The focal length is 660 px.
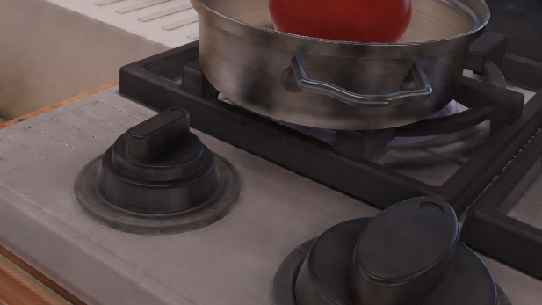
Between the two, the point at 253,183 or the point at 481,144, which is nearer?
the point at 253,183

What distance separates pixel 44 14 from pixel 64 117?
0.178m

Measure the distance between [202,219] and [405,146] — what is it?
86mm

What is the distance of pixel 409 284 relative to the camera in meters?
0.136

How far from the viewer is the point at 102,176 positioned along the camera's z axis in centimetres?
18.7

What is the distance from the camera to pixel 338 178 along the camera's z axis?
203 mm

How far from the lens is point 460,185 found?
0.631 feet

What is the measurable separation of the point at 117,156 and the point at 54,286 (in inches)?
1.53

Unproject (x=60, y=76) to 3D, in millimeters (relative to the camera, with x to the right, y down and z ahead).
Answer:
(-128, -46, 399)

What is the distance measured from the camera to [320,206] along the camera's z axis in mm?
195

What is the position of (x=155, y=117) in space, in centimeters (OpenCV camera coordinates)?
(-3.3, -1.0, 18.9)

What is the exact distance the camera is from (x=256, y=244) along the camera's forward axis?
0.177 m

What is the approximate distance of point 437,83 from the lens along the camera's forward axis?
195 mm

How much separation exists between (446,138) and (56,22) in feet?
0.807

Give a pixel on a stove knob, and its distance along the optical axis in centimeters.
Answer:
(139, 167), 18.1 centimeters

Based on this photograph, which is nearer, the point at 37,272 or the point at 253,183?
the point at 37,272

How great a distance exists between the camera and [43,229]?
17.7cm

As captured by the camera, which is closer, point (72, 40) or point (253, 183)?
point (253, 183)
